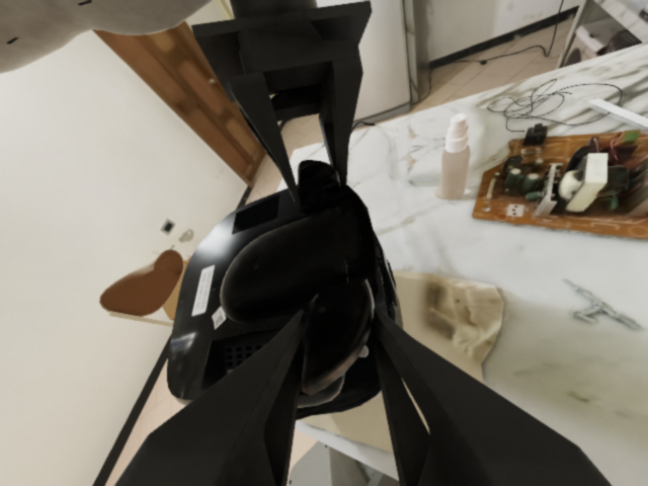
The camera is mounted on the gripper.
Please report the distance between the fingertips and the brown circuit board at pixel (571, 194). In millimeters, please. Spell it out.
three hundred five millimetres
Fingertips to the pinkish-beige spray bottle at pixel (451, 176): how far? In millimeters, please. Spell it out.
two hundred seventy millimetres
